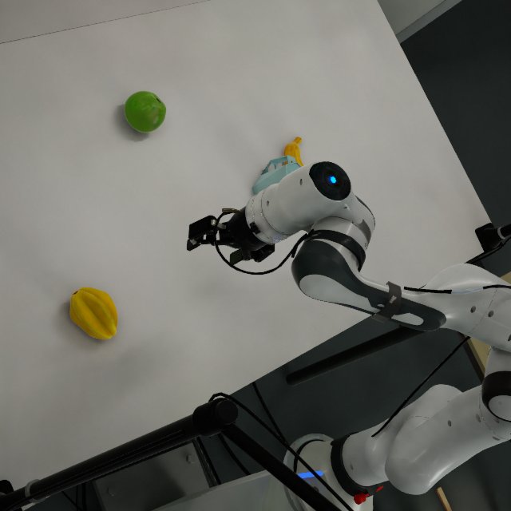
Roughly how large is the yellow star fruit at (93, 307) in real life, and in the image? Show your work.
True span ≈ 9.0 cm
Edge pixels: (93, 288), (93, 337)
Span in pixels = 337 − 288 = 49 px
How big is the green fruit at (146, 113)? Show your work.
True span ≈ 8.4 cm
Edge pixels: (129, 96), (159, 126)
Span in pixels = √((159 − 129)² + (126 − 96)²) = 42 px
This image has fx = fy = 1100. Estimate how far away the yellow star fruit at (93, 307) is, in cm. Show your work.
Depth = focal length × true span ÷ span in pixels = 1100 × 9.0 ÷ 49 = 202.0 cm
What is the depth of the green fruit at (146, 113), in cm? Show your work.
Depth = focal length × true span ÷ span in pixels = 1100 × 8.4 ÷ 42 = 220.0 cm
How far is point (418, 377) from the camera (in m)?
3.601
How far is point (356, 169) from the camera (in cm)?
260.6
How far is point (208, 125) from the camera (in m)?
2.369
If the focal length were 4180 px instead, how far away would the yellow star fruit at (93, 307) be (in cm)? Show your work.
Depth = focal length × true span ÷ span in pixels = 4180 × 9.0 ÷ 49 = 767.8 cm
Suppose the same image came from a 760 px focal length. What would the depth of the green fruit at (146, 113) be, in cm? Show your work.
Depth = focal length × true span ÷ span in pixels = 760 × 8.4 ÷ 42 = 152.0 cm
